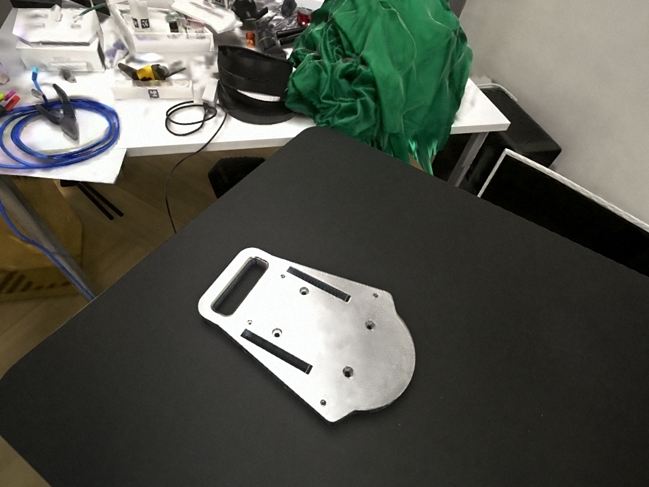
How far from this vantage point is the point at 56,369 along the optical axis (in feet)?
1.367

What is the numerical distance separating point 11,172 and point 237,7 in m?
0.773

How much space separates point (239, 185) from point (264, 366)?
33.2cm

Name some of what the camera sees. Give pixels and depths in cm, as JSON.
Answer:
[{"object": "silver metal plate", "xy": [353, 317], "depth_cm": 47.6}, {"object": "charger", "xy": [211, 99], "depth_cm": 77.4}]

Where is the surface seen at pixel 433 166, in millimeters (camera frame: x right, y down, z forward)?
(552, -391, 1816)

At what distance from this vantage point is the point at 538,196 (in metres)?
1.157

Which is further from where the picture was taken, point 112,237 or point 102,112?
point 112,237

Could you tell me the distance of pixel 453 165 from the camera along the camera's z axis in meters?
1.654

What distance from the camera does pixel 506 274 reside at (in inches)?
22.74

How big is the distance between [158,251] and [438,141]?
67.0cm

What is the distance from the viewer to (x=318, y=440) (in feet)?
1.321

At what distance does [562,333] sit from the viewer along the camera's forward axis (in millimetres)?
522

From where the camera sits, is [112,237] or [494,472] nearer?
[494,472]

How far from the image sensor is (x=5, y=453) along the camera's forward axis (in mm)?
976

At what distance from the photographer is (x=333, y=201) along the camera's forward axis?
24.91 inches

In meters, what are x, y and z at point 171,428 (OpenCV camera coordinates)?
(-0.168, 0.204, 0.393)

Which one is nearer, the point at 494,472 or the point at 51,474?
the point at 51,474

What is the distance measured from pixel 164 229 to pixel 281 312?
1.199 meters
